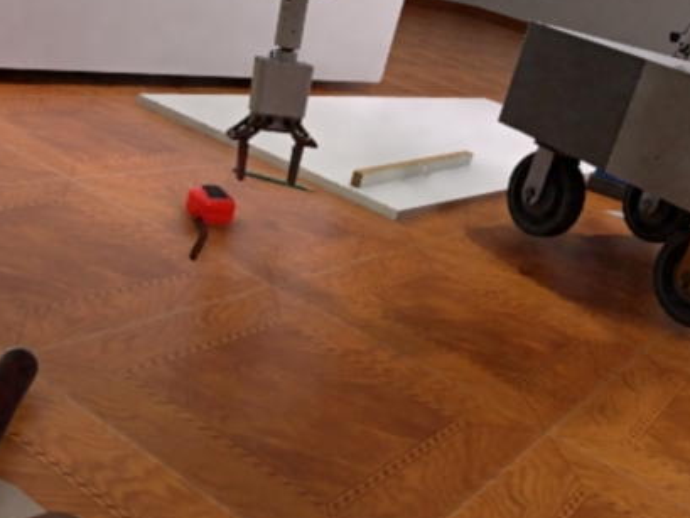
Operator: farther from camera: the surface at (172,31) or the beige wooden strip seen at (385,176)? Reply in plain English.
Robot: The surface at (172,31) is further.
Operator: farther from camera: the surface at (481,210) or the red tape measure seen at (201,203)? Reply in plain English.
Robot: The surface at (481,210) is further.
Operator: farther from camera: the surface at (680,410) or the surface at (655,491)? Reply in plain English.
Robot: The surface at (680,410) is further.
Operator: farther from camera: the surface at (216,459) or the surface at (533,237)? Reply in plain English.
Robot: The surface at (533,237) is further.
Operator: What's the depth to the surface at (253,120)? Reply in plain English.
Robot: 1.36 m or so.
